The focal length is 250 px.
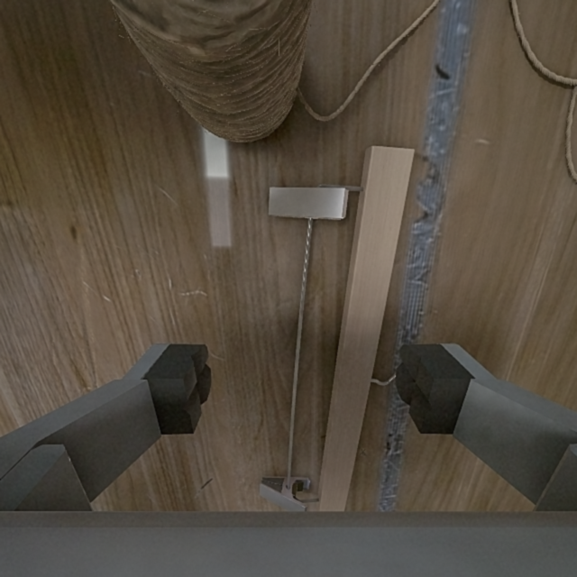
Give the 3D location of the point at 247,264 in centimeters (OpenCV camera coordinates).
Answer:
(-3.1, -1.8, 19.1)

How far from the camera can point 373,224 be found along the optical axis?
16.8 cm

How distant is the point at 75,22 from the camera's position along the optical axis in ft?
0.47

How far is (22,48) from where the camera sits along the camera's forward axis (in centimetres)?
14.7

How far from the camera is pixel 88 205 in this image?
17.6 cm

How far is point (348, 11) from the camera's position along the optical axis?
143 mm

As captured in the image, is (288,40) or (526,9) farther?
(526,9)

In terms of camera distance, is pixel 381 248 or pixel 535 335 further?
pixel 535 335

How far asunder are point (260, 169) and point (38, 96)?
0.14 metres

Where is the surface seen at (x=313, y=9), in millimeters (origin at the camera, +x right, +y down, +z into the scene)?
(14, -158, 142)

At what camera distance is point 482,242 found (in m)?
0.19

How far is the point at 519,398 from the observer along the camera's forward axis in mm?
52

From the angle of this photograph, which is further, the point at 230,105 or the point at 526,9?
the point at 526,9

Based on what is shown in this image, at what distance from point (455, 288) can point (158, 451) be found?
1.034ft

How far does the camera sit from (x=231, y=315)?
0.20 metres

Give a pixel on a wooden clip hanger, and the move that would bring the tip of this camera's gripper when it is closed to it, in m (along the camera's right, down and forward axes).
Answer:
(380, 214), offset (0.056, -0.072, 0.087)

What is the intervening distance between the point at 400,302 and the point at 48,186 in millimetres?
268

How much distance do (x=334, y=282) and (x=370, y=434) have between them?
163 mm
